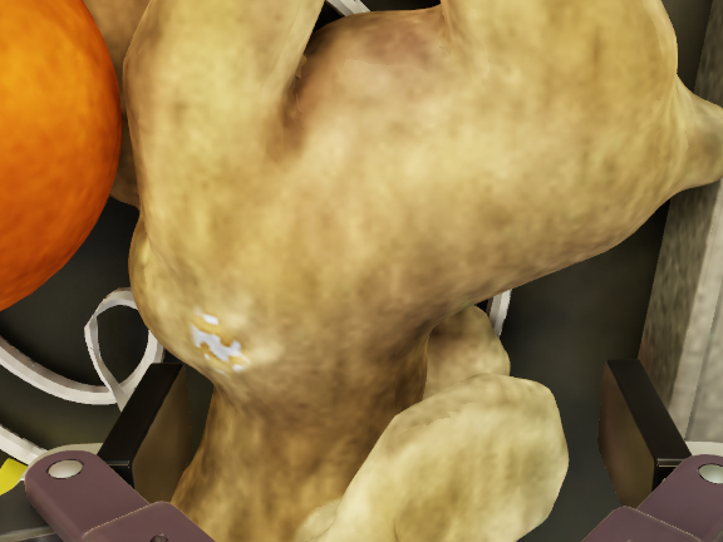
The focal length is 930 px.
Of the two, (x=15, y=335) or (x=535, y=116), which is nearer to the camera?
(x=535, y=116)

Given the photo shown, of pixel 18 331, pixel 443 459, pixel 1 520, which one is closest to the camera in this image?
pixel 1 520

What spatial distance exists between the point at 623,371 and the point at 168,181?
0.303 ft

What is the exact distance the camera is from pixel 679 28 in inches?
7.67

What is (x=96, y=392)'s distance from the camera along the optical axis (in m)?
0.22

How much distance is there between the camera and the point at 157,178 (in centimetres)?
15.8

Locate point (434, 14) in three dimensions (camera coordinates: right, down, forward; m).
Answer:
(0.013, -0.046, 0.164)

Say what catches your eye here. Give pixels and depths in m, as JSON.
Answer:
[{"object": "white cord", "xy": [24, 365], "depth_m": 0.221}]

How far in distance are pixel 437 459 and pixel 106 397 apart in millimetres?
91

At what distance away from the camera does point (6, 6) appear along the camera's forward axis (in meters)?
0.14

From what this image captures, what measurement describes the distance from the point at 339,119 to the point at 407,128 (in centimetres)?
1.2

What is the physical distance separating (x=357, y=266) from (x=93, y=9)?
66 mm

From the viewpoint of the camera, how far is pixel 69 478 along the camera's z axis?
143mm

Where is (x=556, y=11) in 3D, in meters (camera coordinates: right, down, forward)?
(0.030, -0.040, 0.141)

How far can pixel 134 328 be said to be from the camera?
222 mm

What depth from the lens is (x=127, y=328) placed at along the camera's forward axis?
0.22 metres

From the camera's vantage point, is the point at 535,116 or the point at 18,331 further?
the point at 18,331

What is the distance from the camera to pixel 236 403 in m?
0.18
